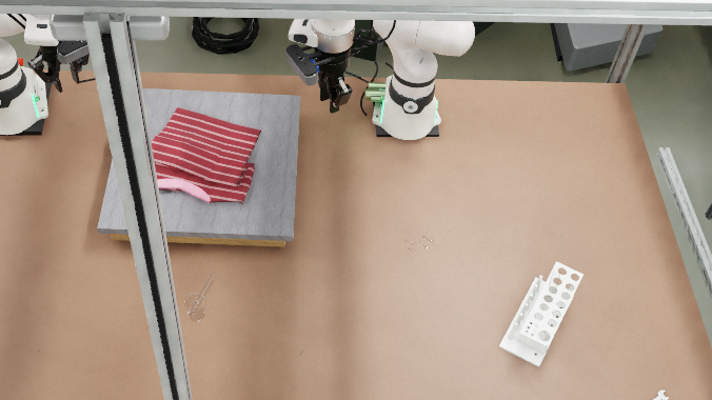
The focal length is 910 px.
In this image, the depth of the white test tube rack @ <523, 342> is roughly 2.1 metres.
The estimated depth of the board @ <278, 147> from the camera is 2.3 metres.
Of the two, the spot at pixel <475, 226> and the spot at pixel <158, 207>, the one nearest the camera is the spot at pixel <158, 207>.
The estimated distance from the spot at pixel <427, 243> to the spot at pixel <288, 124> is 0.5 metres.
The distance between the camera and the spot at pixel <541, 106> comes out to 2.6 metres.
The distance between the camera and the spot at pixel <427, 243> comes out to 2.2 metres.
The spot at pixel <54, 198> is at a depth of 2.2 metres.
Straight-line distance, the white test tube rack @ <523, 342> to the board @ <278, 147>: 0.8 metres.
